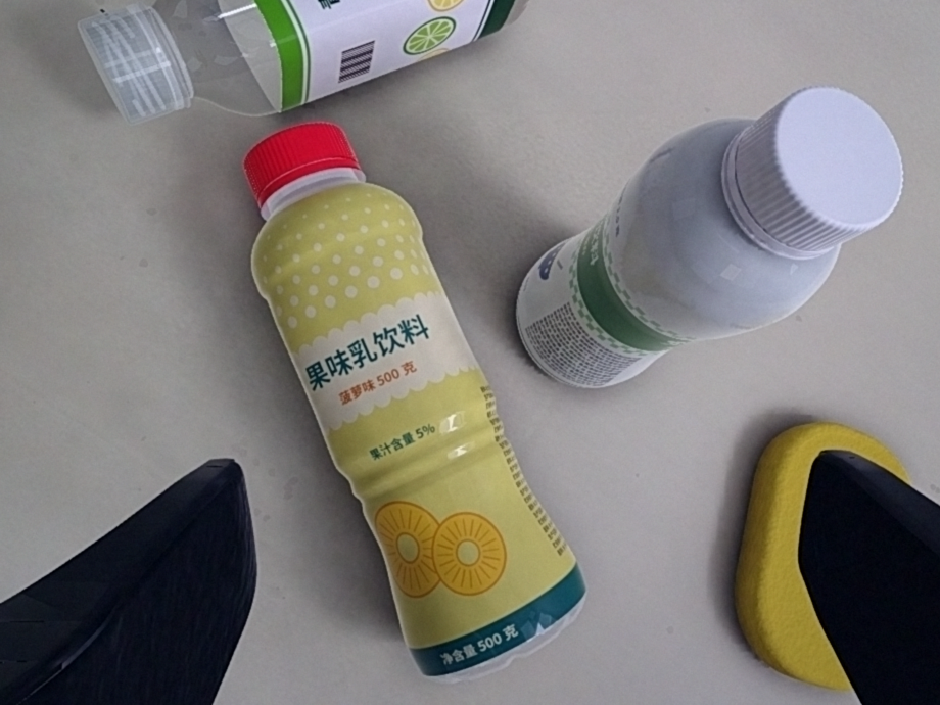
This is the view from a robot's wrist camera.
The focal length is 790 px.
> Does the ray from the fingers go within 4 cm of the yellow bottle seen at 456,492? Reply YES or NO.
NO.
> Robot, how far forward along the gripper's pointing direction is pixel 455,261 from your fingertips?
Around 22.3 cm.
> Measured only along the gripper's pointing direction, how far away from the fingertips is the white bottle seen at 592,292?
Around 15.1 cm.
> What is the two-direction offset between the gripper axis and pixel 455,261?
2.3 cm left, 3.5 cm down.
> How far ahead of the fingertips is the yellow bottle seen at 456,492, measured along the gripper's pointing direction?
Around 11.3 cm.
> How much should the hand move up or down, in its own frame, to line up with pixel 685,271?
0.2 cm up.
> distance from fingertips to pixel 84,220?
Around 25.2 cm.
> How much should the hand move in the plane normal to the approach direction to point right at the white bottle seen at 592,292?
2.8 cm right, 2.3 cm down.
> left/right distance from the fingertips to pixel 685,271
4.7 cm right.
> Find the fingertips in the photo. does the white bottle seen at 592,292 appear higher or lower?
Higher.
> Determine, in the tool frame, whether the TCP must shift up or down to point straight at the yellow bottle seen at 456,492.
Down.
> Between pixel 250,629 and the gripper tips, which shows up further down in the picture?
Pixel 250,629.
